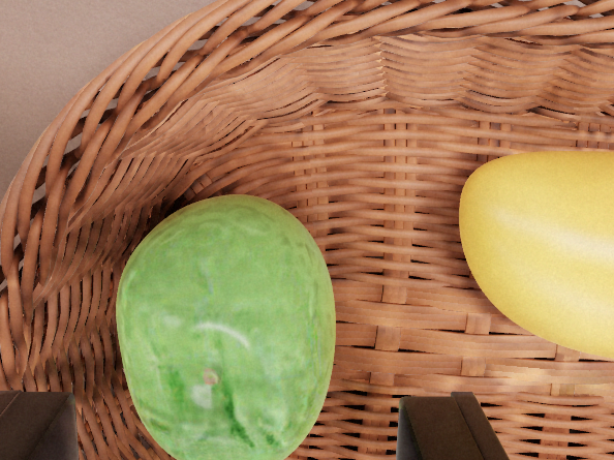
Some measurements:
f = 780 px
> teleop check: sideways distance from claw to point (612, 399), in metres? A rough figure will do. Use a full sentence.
The TCP must translate sideways to align with point (612, 399), by 0.12 m to the right.
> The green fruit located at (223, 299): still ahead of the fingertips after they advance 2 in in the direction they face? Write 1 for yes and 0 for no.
0
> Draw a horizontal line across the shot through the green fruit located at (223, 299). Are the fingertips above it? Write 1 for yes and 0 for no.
0.
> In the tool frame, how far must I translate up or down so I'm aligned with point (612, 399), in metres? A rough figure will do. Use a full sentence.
The up/down move of the end effector in its own frame that lines it up with point (612, 399) is 0.04 m down.
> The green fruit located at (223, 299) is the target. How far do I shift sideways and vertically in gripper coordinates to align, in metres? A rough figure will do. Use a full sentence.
The in-plane displacement from the gripper axis to the green fruit located at (223, 299) amounts to 0.01 m to the left and 0.02 m up.
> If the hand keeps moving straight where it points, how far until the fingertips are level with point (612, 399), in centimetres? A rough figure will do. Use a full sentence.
Projected onto the approach axis, the distance from the fingertips to point (612, 399) comes to 9 cm.
